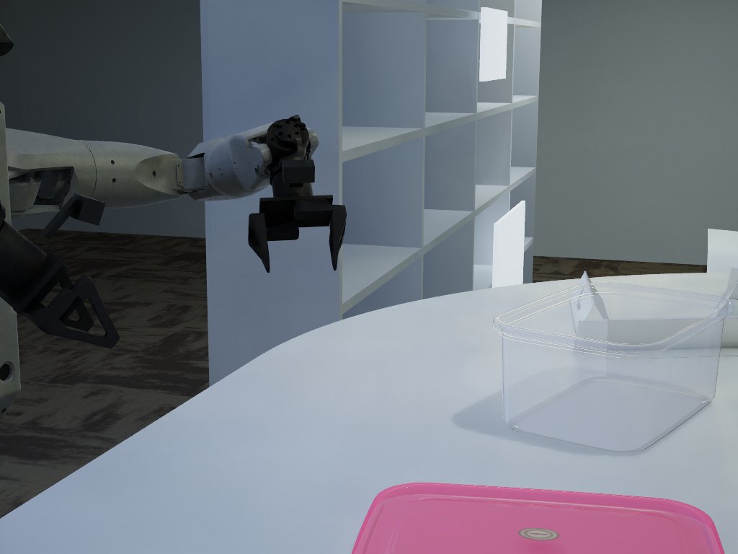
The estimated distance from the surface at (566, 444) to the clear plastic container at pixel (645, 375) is 0.097m.
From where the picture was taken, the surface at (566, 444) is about 0.987m away.
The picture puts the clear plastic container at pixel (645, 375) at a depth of 0.944m.
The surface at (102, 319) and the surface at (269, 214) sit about 0.508m from each other.
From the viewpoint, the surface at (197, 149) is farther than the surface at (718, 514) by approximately 1.201m.
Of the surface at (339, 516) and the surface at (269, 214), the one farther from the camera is the surface at (269, 214).
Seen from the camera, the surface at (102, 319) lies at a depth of 1.121m.
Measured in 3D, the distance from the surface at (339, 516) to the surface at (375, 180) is 2.583m.
